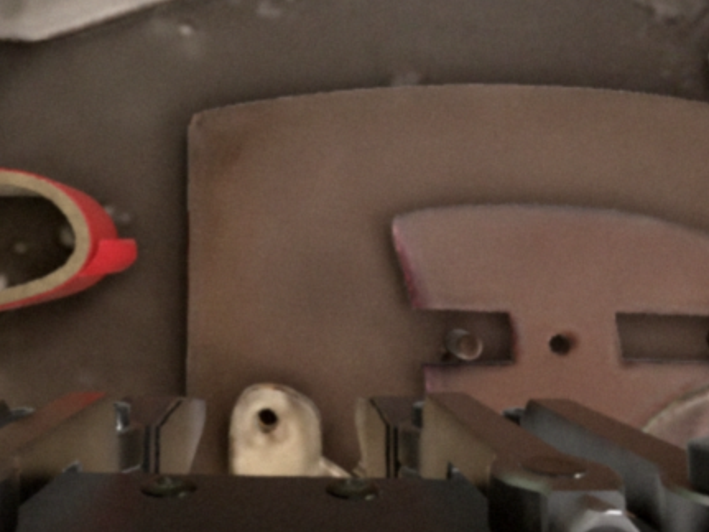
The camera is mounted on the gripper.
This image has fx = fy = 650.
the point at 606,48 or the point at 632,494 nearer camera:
The point at 632,494
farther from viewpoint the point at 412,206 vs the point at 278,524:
The point at 412,206
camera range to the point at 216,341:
17.5 centimetres
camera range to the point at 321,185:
17.8 centimetres
